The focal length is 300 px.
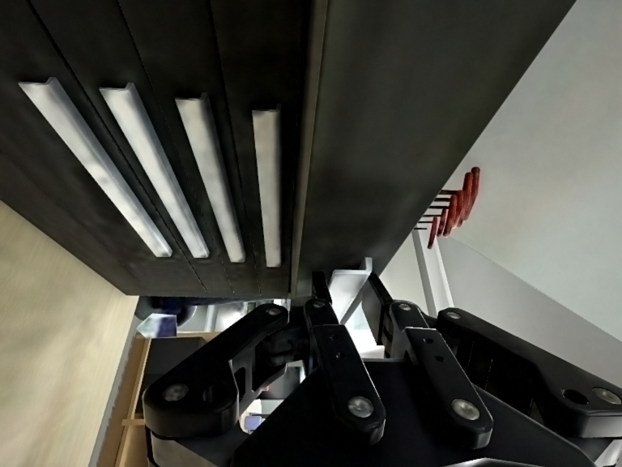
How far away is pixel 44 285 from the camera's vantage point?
390 millimetres

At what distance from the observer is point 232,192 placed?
0.304m

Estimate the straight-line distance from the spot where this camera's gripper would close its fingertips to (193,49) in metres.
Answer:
0.171

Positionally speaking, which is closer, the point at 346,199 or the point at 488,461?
the point at 488,461

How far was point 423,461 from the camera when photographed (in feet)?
0.213

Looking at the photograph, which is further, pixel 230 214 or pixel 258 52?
pixel 230 214

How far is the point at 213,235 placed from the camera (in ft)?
1.237

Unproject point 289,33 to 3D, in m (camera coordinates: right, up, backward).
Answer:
(-0.012, 0.114, -0.172)

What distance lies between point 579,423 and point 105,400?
678 mm

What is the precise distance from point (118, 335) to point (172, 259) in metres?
0.256

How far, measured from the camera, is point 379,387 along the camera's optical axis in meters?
0.085

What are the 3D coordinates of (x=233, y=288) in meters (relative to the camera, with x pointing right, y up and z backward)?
(-0.138, -0.097, -0.536)

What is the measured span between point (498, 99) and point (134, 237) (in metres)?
0.417

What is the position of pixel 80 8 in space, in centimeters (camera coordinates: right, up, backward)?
(-12.9, 12.6, -16.9)

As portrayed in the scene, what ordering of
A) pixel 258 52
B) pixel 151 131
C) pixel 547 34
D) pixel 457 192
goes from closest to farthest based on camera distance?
pixel 547 34, pixel 258 52, pixel 151 131, pixel 457 192

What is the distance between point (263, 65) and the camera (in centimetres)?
18.8

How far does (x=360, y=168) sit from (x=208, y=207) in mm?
261

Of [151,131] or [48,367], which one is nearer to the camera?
[151,131]

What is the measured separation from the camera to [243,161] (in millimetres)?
260

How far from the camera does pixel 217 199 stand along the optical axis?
0.297 meters

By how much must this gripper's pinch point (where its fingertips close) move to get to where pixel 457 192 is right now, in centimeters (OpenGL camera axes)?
(27.4, 11.3, -42.9)

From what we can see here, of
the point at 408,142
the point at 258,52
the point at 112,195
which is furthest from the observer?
the point at 112,195

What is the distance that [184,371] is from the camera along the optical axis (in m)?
0.084

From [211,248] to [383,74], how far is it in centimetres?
38.2

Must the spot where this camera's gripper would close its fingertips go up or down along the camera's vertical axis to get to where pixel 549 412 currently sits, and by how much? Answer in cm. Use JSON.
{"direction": "down", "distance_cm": 1.8}

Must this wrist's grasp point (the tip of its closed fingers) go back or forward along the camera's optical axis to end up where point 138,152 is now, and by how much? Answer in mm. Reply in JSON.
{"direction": "forward", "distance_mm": 77}

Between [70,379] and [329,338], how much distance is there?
0.534 metres
